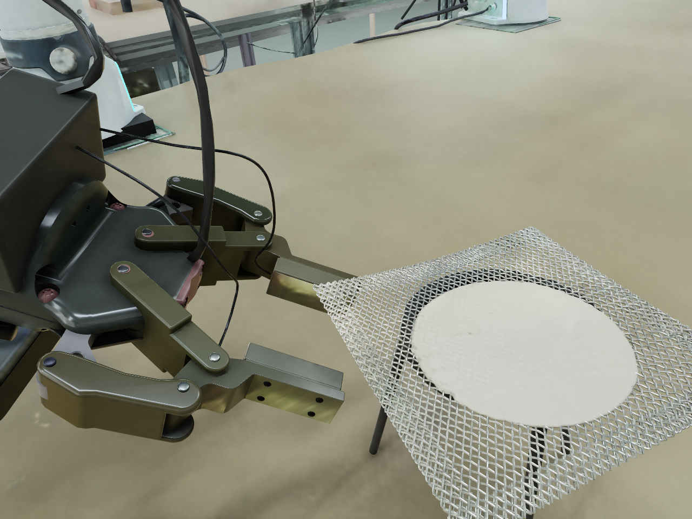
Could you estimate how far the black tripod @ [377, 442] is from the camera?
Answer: 30.5 centimetres
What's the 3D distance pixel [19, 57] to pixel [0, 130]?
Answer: 59.1 centimetres
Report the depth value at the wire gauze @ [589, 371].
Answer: 18.6 centimetres
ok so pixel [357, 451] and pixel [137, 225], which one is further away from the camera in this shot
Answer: Pixel [357, 451]
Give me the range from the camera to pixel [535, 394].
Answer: 17.9 centimetres
